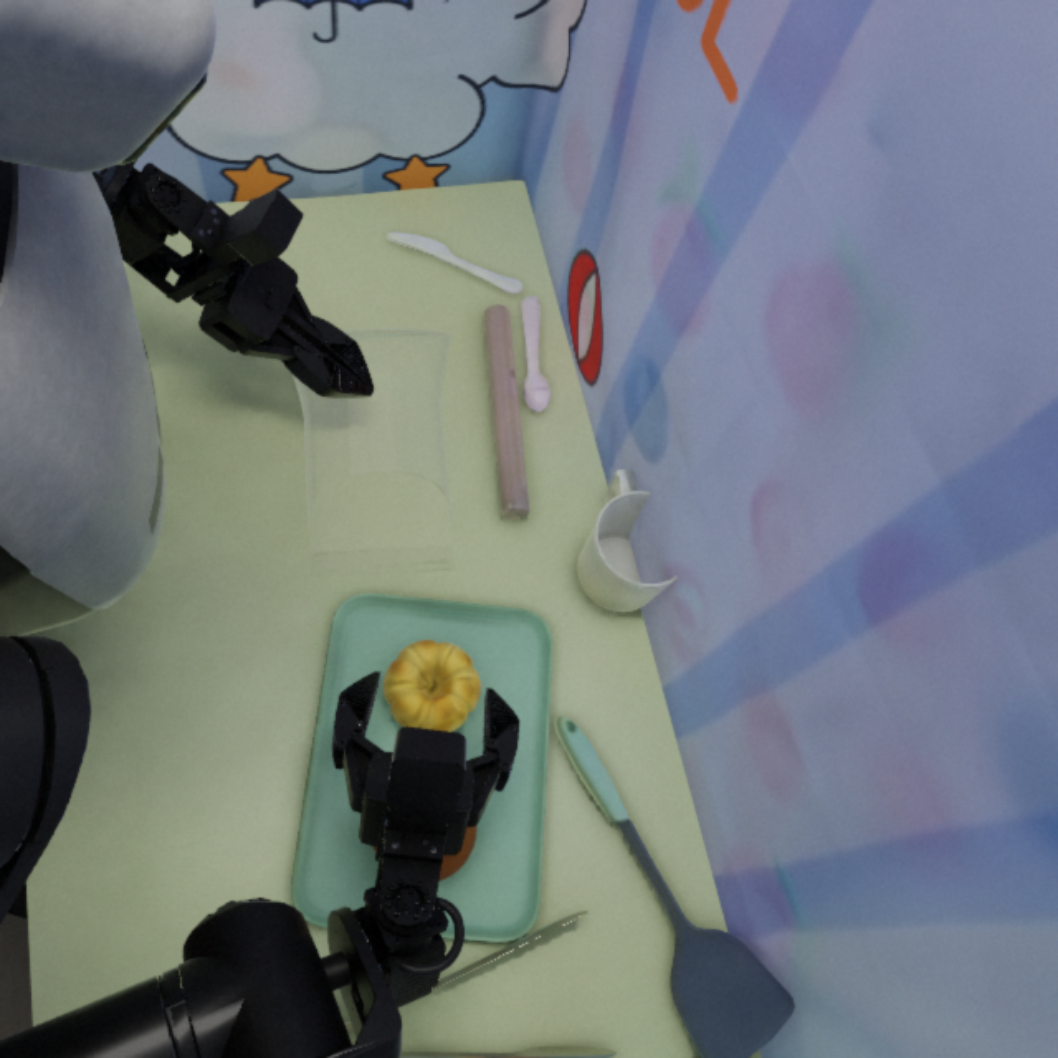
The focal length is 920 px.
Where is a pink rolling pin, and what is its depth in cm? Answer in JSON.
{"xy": [513, 471], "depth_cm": 97.0}
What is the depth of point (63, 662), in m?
0.345
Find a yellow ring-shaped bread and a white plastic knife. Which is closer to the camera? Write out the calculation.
Yellow ring-shaped bread: pixel (422, 695), depth ≈ 84.8 cm
White plastic knife: pixel (481, 273), depth ≈ 108.9 cm
Depths: 84.8 < 108.9
Closer to the camera: yellow ring-shaped bread
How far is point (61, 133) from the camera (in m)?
0.284
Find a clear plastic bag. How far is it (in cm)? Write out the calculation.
Pixel: (371, 458)
Edges: (371, 329), (375, 575)
Span in pixels = √((375 − 371)² + (575 − 329)²) = 246 px
True span ≈ 26.0 cm
Depth = focal length × true span ÷ span in pixels = 920 × 26.0 ÷ 246 = 97.2 cm
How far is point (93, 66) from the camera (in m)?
0.264
